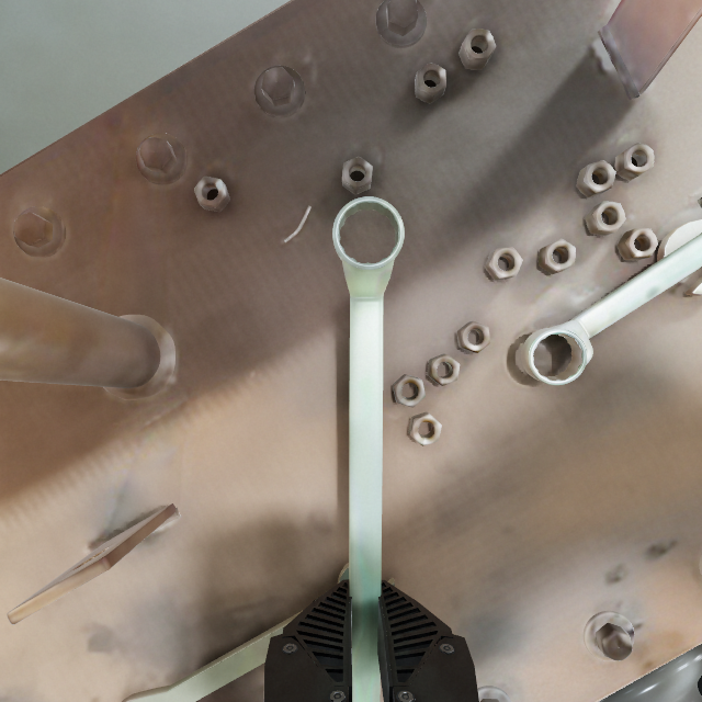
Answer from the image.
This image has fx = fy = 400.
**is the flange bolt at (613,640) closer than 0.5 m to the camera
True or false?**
true

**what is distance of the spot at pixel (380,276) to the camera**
0.15 m

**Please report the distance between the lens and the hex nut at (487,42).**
0.19 m

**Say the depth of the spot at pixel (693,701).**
0.24 m

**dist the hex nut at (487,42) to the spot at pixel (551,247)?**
0.10 m

